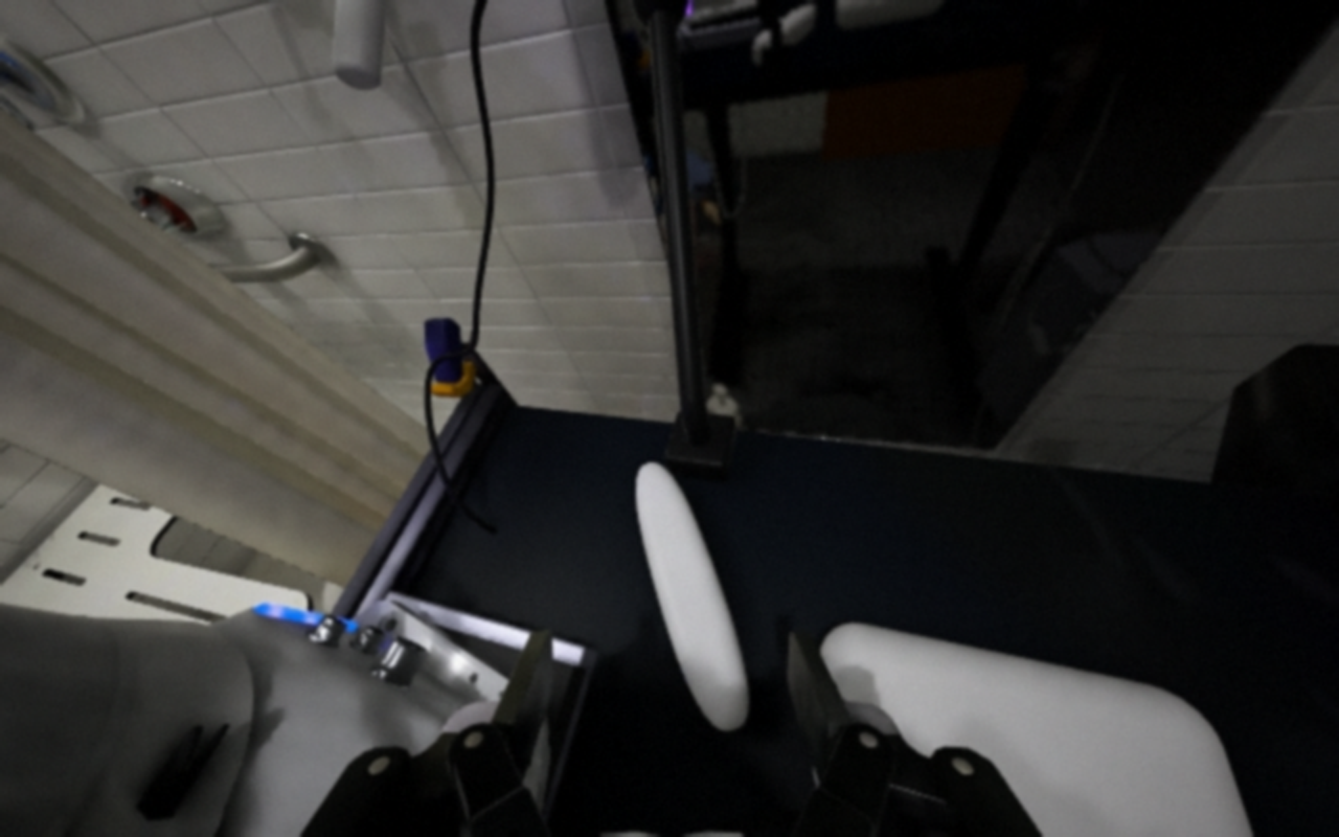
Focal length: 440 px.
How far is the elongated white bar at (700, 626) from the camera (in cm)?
27.6
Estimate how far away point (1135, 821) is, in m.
0.18
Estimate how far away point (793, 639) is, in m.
0.15
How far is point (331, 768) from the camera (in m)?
0.18
